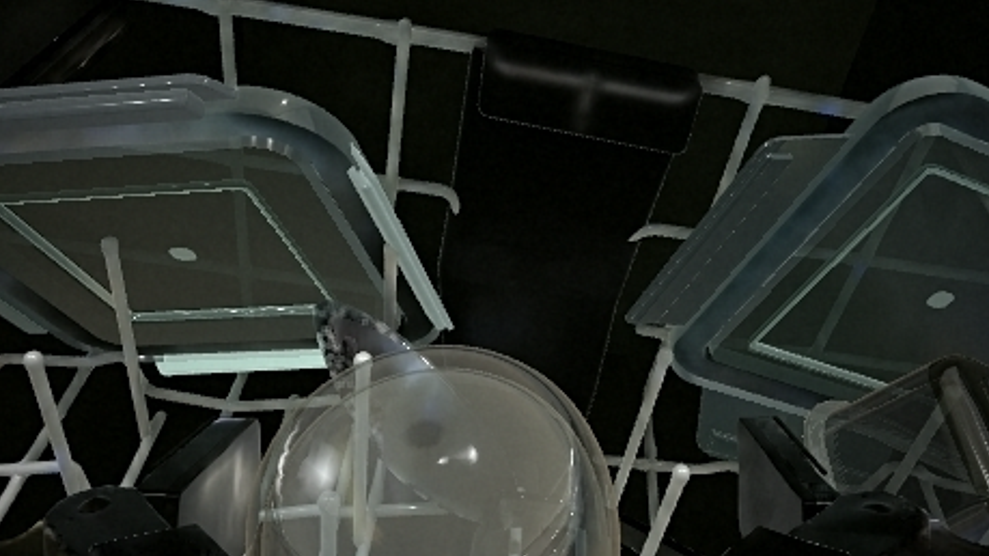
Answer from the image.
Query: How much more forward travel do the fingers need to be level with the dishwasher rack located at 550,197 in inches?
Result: 5.5 inches
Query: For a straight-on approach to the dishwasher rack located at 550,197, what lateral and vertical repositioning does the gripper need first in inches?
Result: 0.5 inches right, 1.4 inches up
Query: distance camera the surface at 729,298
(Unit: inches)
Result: 11.6 inches
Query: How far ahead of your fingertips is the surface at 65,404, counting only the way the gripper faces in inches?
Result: 5.3 inches
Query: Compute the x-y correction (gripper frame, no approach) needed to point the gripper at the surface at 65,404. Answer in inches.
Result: 6.3 inches left, 1.5 inches down
